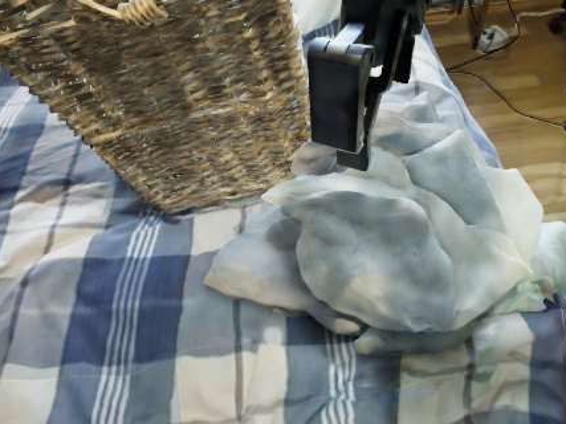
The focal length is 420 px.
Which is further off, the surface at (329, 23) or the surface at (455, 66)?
the surface at (455, 66)
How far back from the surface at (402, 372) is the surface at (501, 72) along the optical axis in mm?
1251 millimeters
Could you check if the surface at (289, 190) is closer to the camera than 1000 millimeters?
yes
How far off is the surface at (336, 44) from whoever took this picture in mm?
195 millimeters
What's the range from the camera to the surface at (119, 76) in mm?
450 millimeters
